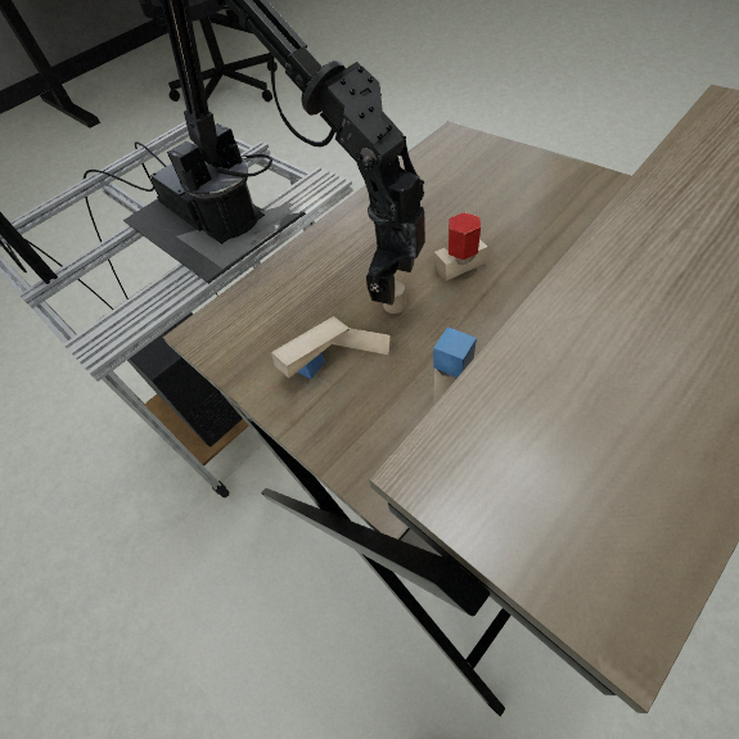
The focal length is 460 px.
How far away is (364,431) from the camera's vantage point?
0.499 meters

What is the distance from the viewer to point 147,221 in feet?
2.521

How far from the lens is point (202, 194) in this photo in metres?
0.655

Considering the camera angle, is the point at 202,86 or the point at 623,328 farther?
the point at 202,86

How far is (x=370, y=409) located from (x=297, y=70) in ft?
1.084

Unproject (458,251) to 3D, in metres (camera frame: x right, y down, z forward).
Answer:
(0.111, -0.148, 0.589)

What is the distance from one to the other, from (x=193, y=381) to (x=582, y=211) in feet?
2.568

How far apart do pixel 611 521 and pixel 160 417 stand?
3.792 ft

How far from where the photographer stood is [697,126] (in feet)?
1.721

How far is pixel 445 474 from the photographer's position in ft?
1.051

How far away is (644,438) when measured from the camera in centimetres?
32.1

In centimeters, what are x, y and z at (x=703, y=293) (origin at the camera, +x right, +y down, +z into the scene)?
(27.4, -6.2, 38.9)

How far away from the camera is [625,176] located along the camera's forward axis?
2.306 feet

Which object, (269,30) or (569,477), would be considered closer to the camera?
(569,477)

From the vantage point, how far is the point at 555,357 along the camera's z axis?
0.367 metres

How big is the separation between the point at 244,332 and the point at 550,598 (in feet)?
1.527

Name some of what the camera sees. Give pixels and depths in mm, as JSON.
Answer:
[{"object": "wooden arch", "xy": [442, 261], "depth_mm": 600}, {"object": "blue cube", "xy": [447, 352], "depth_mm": 398}, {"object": "long wooden block", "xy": [288, 355], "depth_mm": 511}]

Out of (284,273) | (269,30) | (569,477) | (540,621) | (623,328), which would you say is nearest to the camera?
(540,621)
